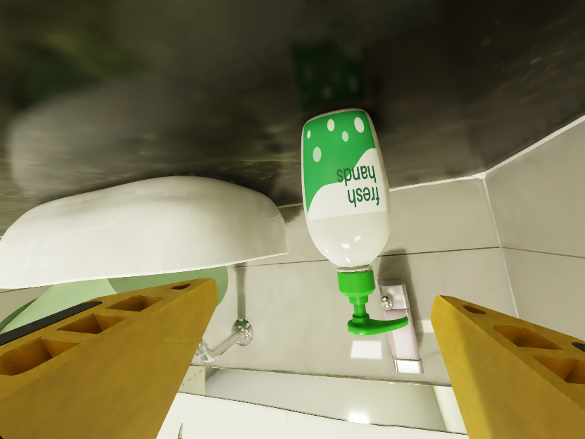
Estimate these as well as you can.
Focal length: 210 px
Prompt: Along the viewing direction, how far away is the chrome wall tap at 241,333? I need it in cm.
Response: About 62.0 cm

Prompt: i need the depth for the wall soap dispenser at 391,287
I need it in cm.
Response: About 42.5 cm

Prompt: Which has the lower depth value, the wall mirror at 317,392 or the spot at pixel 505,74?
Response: The spot at pixel 505,74

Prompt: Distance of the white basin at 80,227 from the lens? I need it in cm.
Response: About 28.5 cm

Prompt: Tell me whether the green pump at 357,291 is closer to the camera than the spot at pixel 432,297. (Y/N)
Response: Y

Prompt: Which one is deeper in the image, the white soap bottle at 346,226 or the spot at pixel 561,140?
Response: The spot at pixel 561,140

